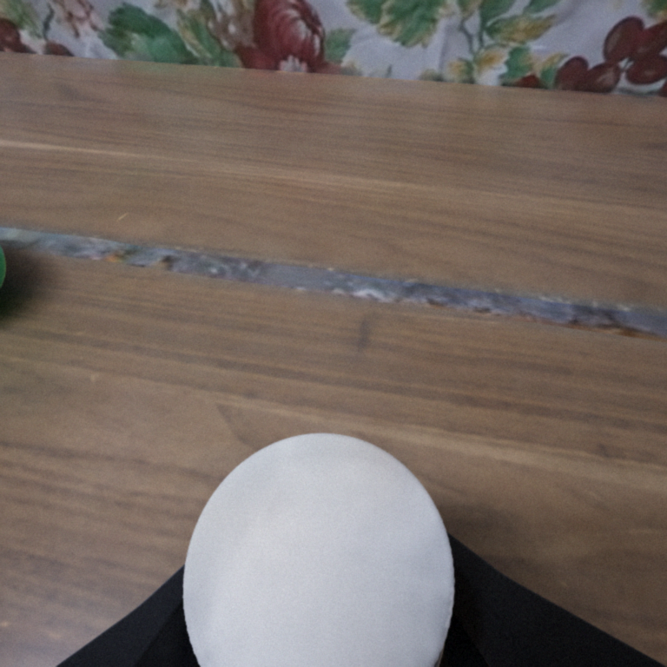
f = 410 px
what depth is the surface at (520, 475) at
Approximately 5.8 in.
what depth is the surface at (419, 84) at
Approximately 14.5 in.
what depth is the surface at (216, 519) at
Approximately 2.4 in.
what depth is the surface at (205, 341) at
Approximately 7.4 in.
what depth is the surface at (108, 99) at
Approximately 14.1 in.
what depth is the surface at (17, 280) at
Approximately 8.5 in.
